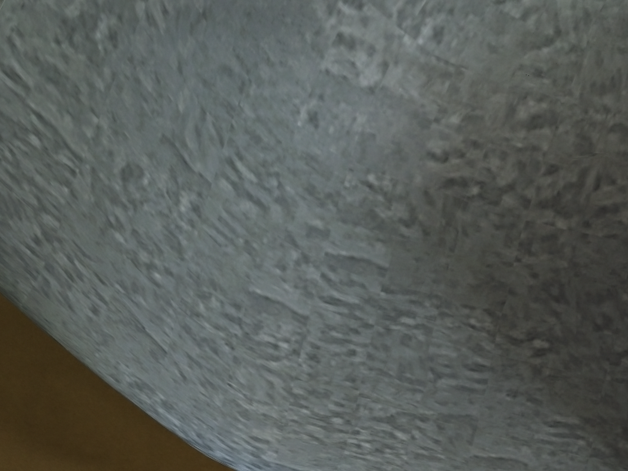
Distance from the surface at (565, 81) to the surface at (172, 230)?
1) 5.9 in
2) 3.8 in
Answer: 1
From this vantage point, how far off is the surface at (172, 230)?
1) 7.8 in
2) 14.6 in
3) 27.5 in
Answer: 3
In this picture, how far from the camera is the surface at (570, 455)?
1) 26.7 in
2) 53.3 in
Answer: 1
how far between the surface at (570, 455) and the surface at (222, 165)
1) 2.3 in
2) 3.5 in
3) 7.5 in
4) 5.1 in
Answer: 4
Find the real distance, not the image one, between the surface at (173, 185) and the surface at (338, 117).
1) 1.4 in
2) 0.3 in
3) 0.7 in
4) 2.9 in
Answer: 4
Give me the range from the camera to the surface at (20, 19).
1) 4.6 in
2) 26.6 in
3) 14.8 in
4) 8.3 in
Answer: 2
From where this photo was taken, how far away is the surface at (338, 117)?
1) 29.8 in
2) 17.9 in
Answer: 1
